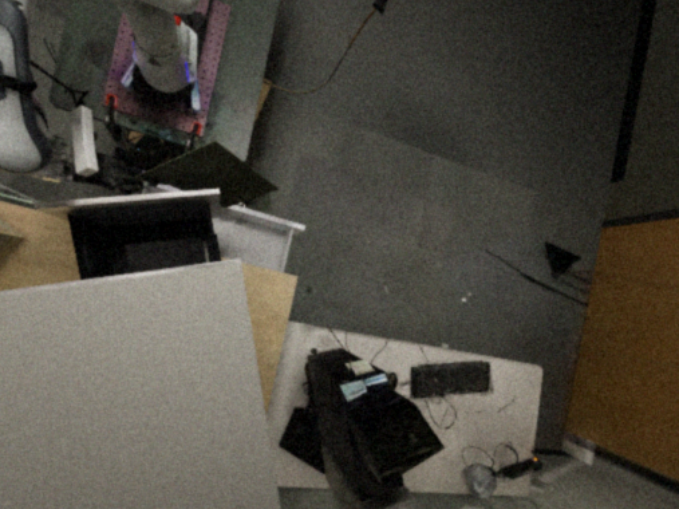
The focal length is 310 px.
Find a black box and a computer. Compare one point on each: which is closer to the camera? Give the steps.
Black box: at (401, 445), depth: about 88.7 cm
Computer: at (334, 369), depth: about 113.1 cm
Compare the depths: 88.7 < 113.1
Answer: black box
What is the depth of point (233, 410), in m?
0.444
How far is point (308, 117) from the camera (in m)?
2.051
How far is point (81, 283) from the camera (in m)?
0.389
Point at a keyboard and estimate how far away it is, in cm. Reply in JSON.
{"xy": [421, 386], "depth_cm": 152.2}
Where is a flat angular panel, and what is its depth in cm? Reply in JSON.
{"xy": [200, 162], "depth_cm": 74.6}
